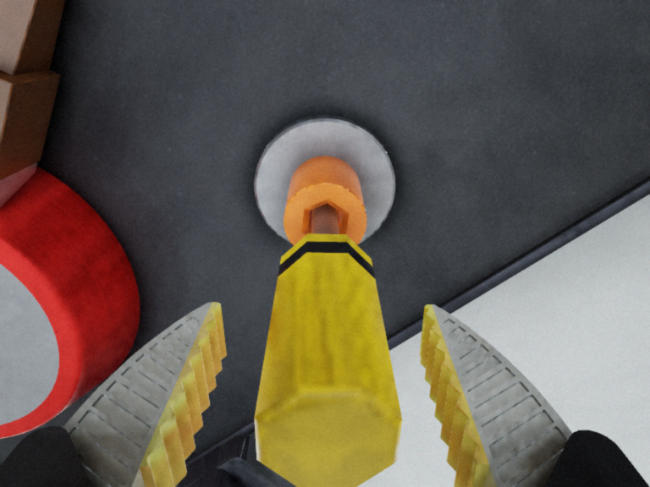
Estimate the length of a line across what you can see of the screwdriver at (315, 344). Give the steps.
Physical size ≈ 2.3 cm
Opposite edges: (266, 344), (387, 344)
Size in pixels = 387 - 266 = 121 px
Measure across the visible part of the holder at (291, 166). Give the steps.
Physical size ≈ 5.5 cm
Opposite edges: (254, 181), (395, 179)
Size in pixels = √((395 - 254)² + (181 - 179)²) = 141 px
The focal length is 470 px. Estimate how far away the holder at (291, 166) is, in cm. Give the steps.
Distance from the camera = focal length × physical size / size in pixels = 470 × 5.5 / 141 = 18.3 cm
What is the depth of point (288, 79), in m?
0.176
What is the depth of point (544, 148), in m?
0.188
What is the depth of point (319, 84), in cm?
17.7
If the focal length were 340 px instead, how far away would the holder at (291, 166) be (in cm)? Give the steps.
Distance from the camera = focal length × physical size / size in pixels = 340 × 5.5 / 141 = 13.3 cm
